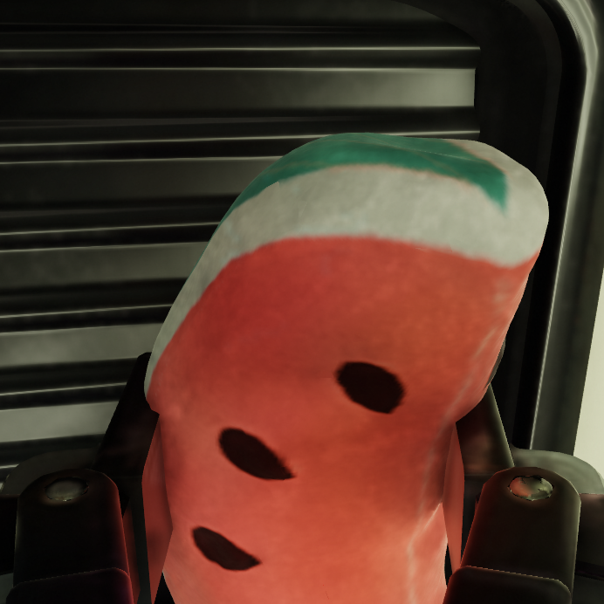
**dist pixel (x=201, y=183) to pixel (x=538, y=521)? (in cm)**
11.4 cm.

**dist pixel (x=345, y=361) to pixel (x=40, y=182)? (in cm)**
9.6 cm.

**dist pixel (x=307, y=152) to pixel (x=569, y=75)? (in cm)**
7.9 cm.

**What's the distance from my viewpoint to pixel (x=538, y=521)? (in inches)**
4.6 in.

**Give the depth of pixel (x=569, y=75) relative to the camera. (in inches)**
7.4 in.

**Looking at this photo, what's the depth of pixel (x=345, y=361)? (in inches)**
5.0 in.

